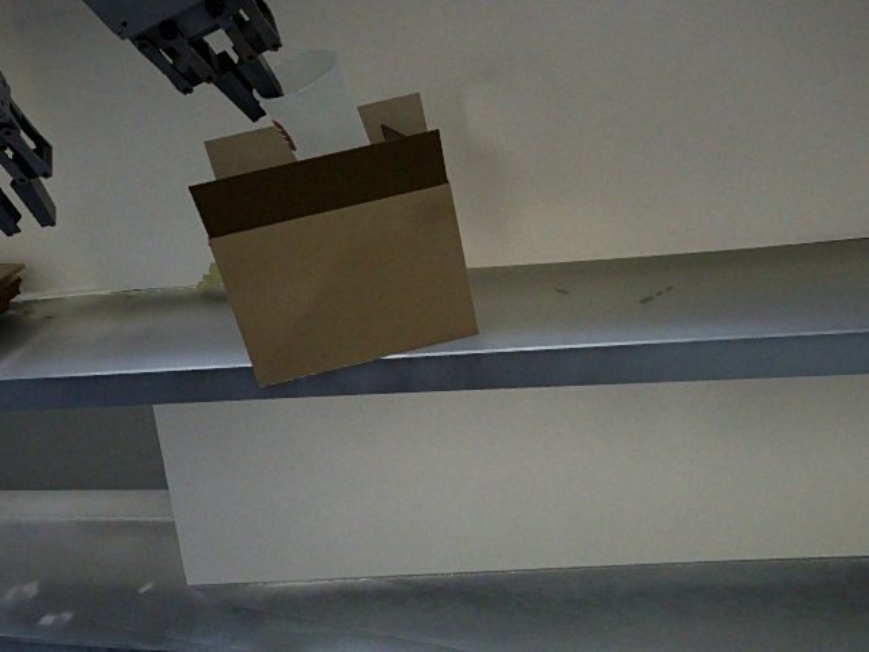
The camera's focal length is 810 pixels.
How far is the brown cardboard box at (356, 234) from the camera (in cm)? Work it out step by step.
True size ≈ 19.1 cm
Opposite edges: (217, 267), (456, 211)
Size in pixels = √((456 − 217)² + (267 − 211)²) = 245 px
Depth = focal length × true size ÷ size in pixels = 810 × 19.1 ÷ 245 = 63.1 cm
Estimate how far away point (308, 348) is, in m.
0.670
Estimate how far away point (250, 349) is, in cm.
66.4
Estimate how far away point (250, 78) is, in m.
0.592
